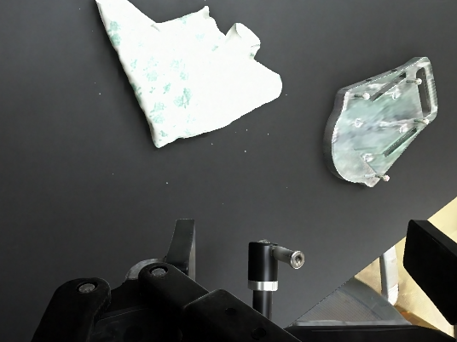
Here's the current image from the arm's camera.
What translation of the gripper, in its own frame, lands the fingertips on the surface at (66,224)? Left 8.3 inches / down 4.6 inches / forward 10.2 inches
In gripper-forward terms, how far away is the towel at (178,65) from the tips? 11.5 inches
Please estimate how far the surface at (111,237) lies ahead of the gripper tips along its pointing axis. 11.1 inches
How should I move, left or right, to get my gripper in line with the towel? Left
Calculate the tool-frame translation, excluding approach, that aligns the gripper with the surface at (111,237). Left 6.6 inches / down 5.7 inches
